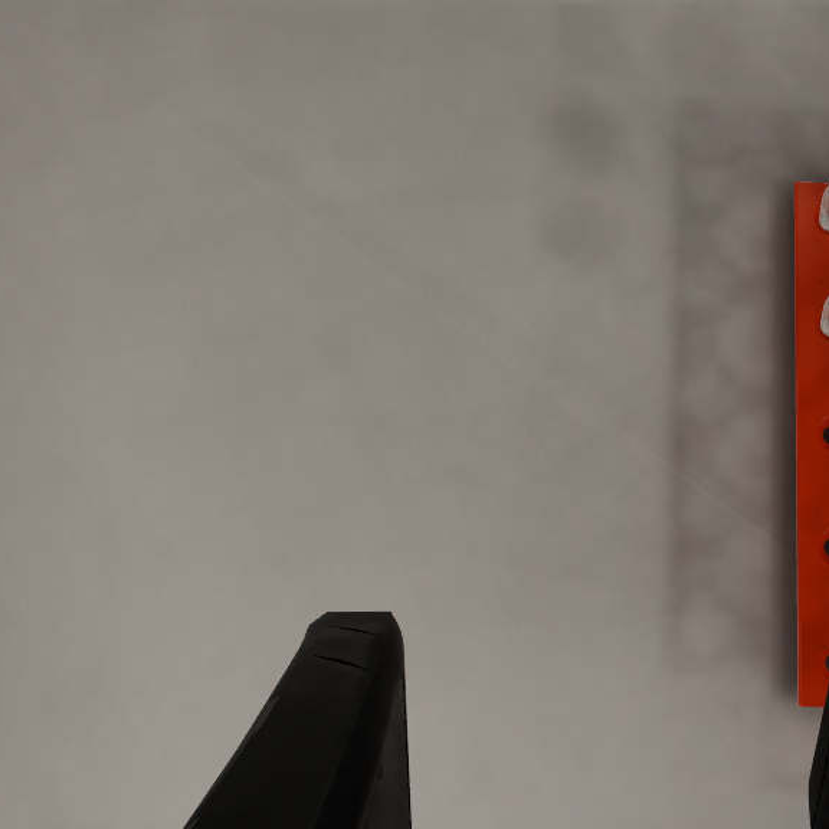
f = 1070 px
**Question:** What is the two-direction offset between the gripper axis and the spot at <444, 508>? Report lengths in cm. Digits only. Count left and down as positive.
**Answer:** (3.0, 13.8)

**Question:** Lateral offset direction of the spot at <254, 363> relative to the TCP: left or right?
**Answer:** left

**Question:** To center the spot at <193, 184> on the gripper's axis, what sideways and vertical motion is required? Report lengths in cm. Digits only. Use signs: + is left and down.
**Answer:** (11.5, 5.1)

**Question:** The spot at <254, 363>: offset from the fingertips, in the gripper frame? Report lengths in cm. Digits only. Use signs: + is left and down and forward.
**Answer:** (9.2, 9.9, 25.2)

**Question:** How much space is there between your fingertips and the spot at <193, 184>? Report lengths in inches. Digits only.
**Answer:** 12.4

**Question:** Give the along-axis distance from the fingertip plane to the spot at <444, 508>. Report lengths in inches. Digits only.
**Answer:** 8.9

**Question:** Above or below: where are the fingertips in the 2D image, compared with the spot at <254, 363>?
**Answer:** below

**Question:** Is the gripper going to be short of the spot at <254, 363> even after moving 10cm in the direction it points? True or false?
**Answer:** true

